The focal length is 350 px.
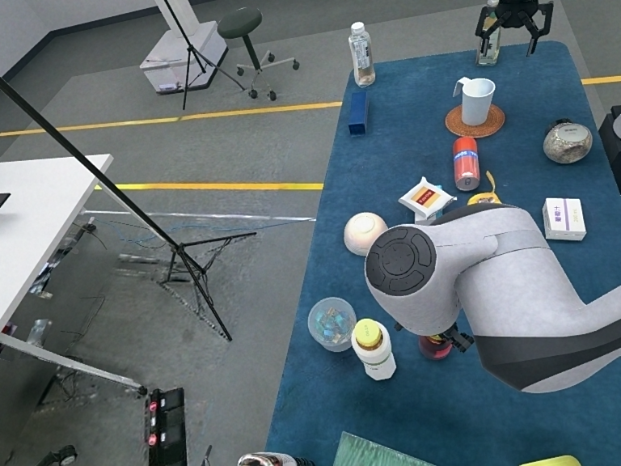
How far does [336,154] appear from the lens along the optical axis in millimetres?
1093

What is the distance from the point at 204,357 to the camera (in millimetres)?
1611

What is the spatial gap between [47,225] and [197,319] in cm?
78.5

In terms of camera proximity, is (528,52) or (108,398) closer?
(528,52)

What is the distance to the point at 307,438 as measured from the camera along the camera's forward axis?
2.213 ft

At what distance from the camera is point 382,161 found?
1.026 metres

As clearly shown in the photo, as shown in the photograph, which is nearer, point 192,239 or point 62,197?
point 62,197

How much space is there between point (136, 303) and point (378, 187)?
1.551 m

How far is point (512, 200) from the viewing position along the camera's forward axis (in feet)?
2.776

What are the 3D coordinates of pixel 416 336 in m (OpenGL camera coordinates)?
(0.221, -0.218, -0.728)

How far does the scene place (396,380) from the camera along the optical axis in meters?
0.691

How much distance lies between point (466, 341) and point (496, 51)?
101.2cm

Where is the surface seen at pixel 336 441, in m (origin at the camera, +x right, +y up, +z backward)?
(0.050, -0.396, -0.660)

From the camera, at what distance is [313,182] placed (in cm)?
205.3

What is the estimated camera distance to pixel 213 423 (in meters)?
1.438

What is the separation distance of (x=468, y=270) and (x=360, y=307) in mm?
480

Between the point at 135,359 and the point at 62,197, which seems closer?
the point at 62,197
